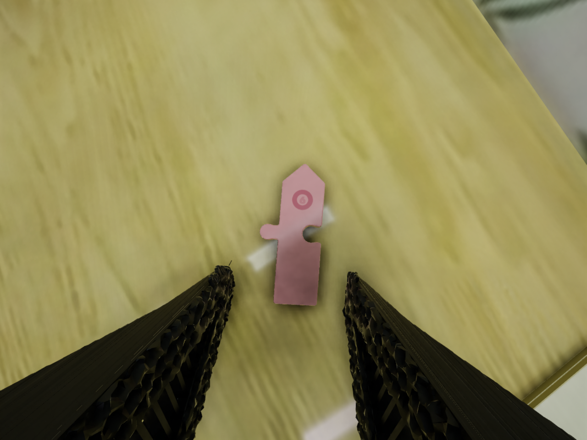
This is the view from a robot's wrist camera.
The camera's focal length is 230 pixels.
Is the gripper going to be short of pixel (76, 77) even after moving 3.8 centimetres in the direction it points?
yep

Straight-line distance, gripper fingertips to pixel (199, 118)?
10.2 centimetres

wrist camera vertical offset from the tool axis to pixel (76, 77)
up 7.9 centimetres

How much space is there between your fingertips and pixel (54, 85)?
17.7 centimetres

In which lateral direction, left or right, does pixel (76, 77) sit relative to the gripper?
left

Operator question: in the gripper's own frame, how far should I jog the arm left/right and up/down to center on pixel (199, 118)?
left 5.3 centimetres, then up 5.8 centimetres

